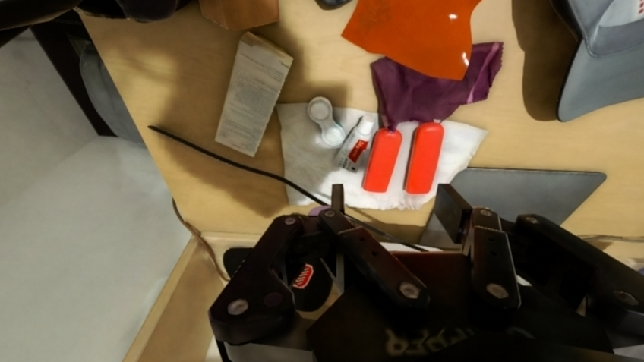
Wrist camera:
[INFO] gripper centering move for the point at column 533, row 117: 22 cm right and 2 cm up.
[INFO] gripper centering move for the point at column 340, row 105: 3 cm left and 4 cm up.
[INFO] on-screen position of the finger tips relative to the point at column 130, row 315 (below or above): Above.
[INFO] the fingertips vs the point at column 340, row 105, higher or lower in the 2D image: Lower.
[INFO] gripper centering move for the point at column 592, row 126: 31 cm right and 1 cm up.
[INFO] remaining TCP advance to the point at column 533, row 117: 18 cm.
